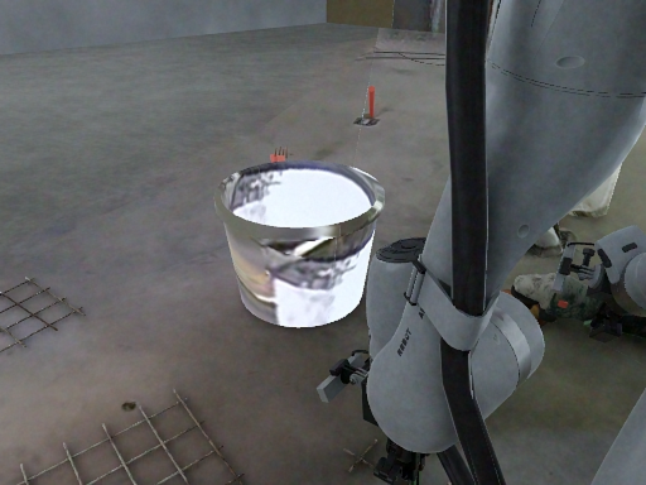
- Need depth of the shiny bucket near (327, 207) from the camera. (Unit: centimetres) Answer in a sentence.
- The depth of the shiny bucket near (327, 207) is 111.4cm.
- Need depth of the point at (534, 78) from the camera. (Unit: centimetres) Answer in a sentence.
- The depth of the point at (534, 78) is 31.1cm.
- Need depth of the point at (462, 336) from the camera. (Unit: centimetres) Answer in a sentence.
- The depth of the point at (462, 336) is 33.4cm.
- Need depth of the point at (483, 437) from the camera. (Unit: centimetres) Answer in a sentence.
- The depth of the point at (483, 437) is 35.4cm.
- Need depth of the point at (371, 272) from the camera. (Unit: centimetres) Answer in a sentence.
- The depth of the point at (371, 272) is 52.1cm.
- Need depth of the point at (396, 456) from the camera. (Unit: centimetres) Answer in a sentence.
- The depth of the point at (396, 456) is 59.5cm.
- What's the z-distance of the point at (507, 327) from the camera, in centimetres? Answer in a sentence.
- The camera sees the point at (507, 327) at a depth of 45.0cm.
- Let me know the depth of the point at (505, 370). (Unit: centimetres) Answer in a sentence.
- The z-distance from the camera to the point at (505, 370) is 43.2cm.
